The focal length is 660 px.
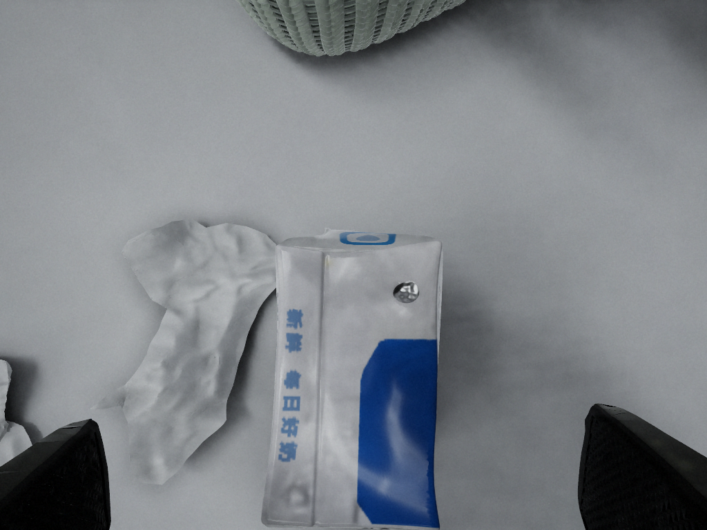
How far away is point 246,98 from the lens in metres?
0.27

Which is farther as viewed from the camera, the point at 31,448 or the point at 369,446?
the point at 369,446

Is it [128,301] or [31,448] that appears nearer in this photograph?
[31,448]

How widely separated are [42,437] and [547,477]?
0.625 ft

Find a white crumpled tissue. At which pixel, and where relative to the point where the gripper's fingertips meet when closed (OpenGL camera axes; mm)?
[192,354], offset (-54, 4, -104)

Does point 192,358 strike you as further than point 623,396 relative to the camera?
No

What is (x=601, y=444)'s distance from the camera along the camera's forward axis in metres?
0.11

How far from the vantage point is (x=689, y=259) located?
258 mm

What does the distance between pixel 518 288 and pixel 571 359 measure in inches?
1.32

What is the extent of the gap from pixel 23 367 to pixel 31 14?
14.4 centimetres

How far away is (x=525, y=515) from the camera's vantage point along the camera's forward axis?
24.5cm

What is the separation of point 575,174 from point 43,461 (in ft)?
0.73

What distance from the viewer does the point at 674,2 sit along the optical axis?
0.27 meters

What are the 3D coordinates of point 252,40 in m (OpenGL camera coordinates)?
(-0.041, 0.092, -0.270)

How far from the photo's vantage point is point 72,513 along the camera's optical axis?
0.11 metres

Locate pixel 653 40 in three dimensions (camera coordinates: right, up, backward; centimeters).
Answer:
(12.3, 9.2, -27.1)

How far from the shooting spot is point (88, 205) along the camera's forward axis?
0.26 meters

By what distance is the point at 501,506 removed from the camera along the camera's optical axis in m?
0.25
